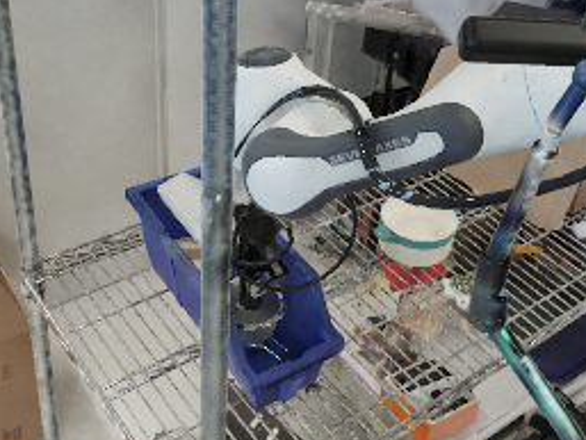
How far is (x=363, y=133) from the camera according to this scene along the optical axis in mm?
739

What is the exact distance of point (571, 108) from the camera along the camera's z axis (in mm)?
583

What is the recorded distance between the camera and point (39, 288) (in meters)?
1.258

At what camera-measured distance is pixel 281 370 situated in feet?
3.343

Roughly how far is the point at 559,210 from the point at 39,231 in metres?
1.257

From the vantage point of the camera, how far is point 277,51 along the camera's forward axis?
899 millimetres

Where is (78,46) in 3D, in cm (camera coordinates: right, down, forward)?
(-47.2, -38.9, 182.0)

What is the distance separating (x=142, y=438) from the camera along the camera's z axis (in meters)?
1.910

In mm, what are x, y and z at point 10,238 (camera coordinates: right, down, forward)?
(-654, 31, 2005)

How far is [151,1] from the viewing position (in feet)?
6.096

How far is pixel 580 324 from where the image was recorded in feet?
5.741

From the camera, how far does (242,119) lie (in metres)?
0.901

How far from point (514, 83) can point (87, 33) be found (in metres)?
1.311

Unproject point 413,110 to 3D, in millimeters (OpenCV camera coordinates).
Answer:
(114, -103, 749)
